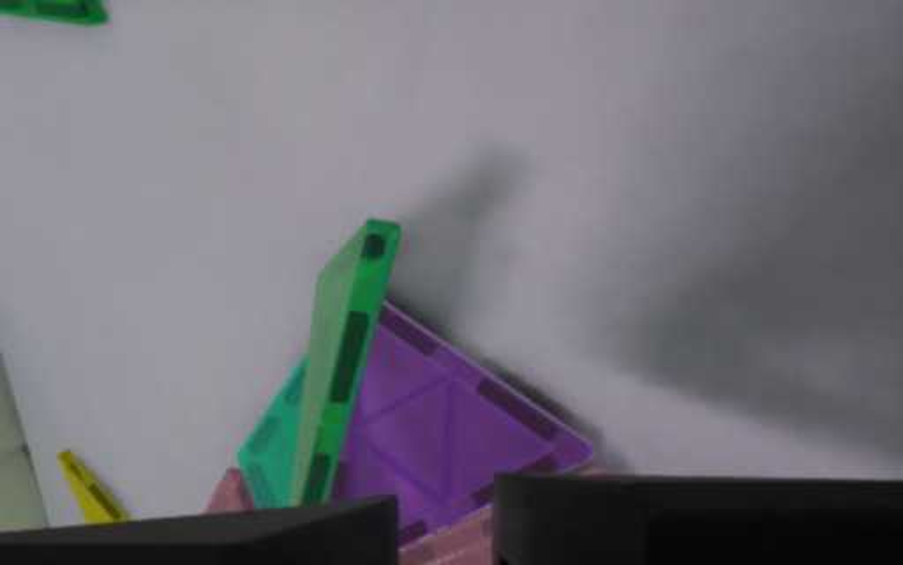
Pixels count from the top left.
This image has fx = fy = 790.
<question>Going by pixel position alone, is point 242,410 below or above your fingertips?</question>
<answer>above</answer>
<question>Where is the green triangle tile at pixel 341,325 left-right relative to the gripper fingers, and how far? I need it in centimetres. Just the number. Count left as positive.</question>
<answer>1.8</answer>
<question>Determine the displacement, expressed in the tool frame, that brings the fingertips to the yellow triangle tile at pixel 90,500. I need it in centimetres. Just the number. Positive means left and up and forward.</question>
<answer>[16.0, -9.4, 22.6]</answer>
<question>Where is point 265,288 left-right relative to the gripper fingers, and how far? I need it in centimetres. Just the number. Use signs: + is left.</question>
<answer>5.0</answer>
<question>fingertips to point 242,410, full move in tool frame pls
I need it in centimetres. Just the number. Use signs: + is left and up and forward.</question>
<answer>[6.6, -2.5, 13.5]</answer>
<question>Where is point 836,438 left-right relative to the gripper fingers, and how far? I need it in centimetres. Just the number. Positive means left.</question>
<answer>-6.7</answer>
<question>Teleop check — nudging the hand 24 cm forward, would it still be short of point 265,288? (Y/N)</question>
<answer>N</answer>
